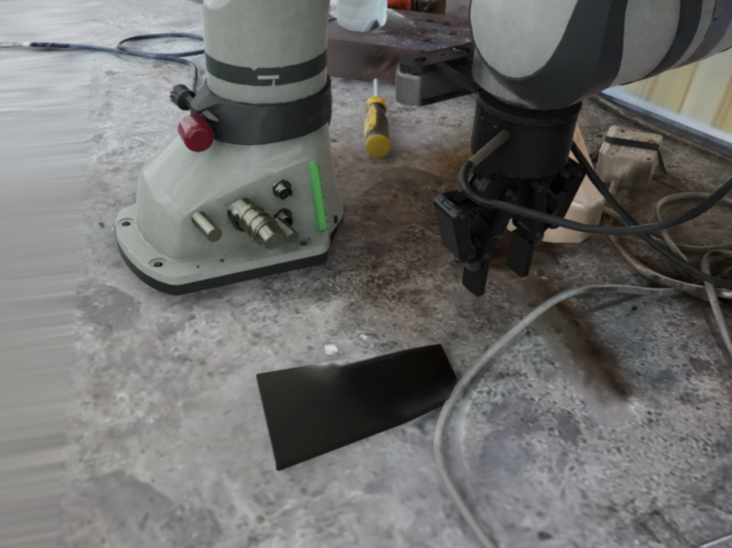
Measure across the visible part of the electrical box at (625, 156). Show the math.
Actual size ~ 7.5 cm
Opposite edges: (595, 151), (664, 164)
Size in pixels = sqrt((664 - 595)**2 + (164 - 151)**2) = 70 px
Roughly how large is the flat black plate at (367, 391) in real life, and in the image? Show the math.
Actual size ~ 15.3 cm
Opposite edges: (265, 422), (456, 379)
Size in pixels = sqrt((456 - 265)**2 + (422 - 379)**2) = 196 px
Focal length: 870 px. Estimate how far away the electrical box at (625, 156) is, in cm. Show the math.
Depth = focal length * actual size / size in pixels = 870 * 7.5 / 70 = 93.2 cm
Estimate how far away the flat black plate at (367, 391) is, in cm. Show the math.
Depth = focal length * actual size / size in pixels = 870 * 15.3 / 196 = 67.9 cm
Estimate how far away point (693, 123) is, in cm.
106.3
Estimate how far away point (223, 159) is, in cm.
76.2
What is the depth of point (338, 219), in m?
0.848
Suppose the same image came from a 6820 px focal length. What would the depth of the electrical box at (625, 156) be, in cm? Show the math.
Depth = focal length * actual size / size in pixels = 6820 * 7.5 / 70 = 730.7 cm
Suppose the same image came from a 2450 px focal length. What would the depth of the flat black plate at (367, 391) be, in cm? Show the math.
Depth = focal length * actual size / size in pixels = 2450 * 15.3 / 196 = 191.2 cm
